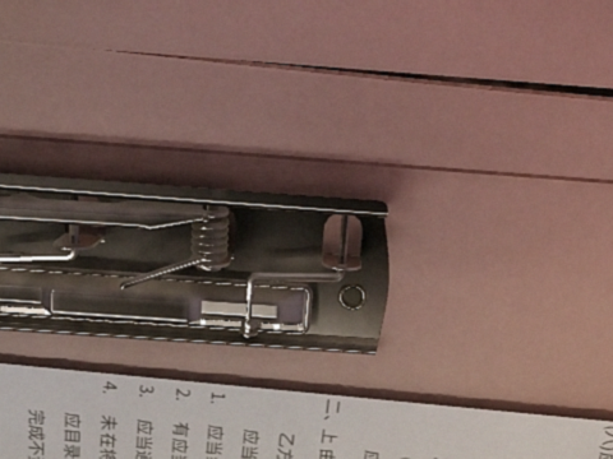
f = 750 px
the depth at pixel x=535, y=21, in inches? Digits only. 5.1
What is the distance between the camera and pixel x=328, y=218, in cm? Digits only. 14.1
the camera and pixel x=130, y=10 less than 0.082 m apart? no
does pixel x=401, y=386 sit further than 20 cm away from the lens no
